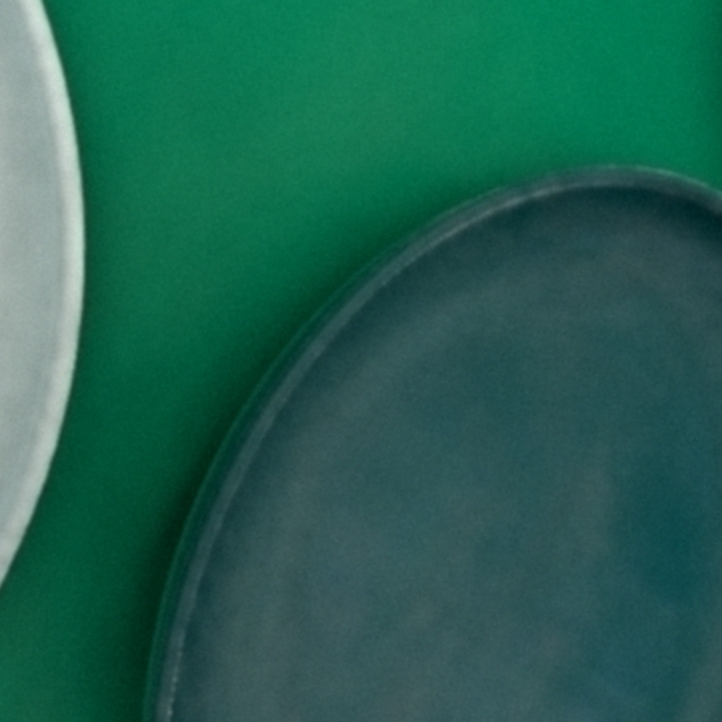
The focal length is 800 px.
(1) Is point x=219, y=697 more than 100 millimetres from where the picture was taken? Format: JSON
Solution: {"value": true}
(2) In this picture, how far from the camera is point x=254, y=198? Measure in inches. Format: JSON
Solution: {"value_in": 6.1}
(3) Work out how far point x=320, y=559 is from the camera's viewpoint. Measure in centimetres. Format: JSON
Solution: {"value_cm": 16.9}
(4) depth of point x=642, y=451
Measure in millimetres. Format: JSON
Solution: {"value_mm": 218}
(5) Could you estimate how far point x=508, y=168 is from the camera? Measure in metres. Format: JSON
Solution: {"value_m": 0.189}
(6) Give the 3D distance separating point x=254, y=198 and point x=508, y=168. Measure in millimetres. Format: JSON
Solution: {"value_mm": 66}
